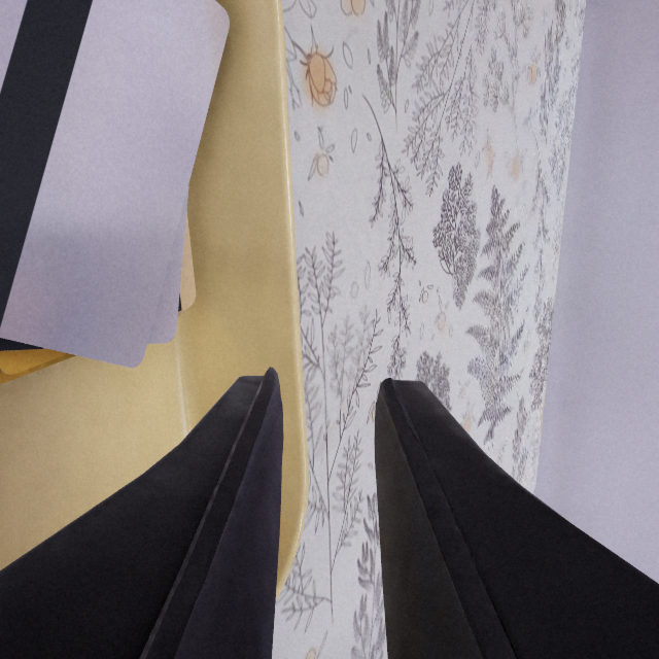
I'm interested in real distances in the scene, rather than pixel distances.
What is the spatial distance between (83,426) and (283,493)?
0.191 feet

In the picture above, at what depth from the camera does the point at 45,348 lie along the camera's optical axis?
0.482ft

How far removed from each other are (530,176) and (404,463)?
421 millimetres

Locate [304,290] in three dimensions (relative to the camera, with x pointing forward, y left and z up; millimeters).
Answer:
(275, 9, 14)

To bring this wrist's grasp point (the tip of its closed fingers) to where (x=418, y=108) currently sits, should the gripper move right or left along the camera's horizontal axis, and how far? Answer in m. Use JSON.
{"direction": "right", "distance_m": 0.039}

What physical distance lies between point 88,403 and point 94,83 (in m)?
0.085

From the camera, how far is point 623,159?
1.783 ft

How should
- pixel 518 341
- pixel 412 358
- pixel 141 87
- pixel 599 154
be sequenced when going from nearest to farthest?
1. pixel 141 87
2. pixel 412 358
3. pixel 518 341
4. pixel 599 154

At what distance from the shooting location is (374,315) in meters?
0.322

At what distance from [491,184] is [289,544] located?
268 millimetres

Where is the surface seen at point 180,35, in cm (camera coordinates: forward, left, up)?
(16.2, 3.2, 6.4)

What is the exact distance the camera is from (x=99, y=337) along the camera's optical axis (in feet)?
0.507

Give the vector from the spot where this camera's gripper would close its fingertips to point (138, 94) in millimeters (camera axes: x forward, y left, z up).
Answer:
(50, 40, 70)

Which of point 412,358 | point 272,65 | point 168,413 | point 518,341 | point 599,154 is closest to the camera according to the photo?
point 272,65

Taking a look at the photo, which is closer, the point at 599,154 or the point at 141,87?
the point at 141,87

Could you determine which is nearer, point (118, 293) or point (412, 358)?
point (118, 293)

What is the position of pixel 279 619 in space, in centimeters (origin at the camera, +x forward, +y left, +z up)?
(29.1, 2.0, -11.4)

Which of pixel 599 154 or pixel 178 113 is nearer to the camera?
pixel 178 113

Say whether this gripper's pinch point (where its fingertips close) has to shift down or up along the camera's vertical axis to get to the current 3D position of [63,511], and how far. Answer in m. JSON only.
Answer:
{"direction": "down", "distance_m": 0.027}

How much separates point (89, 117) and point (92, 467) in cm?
9.6

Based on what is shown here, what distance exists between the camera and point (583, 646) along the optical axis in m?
0.047

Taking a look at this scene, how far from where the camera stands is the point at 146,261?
16.3 cm

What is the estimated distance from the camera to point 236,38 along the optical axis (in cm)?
18.0

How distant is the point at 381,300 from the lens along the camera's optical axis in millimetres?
325

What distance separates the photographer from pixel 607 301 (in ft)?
1.841

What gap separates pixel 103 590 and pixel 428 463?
34 millimetres

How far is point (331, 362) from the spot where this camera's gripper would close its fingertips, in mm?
193
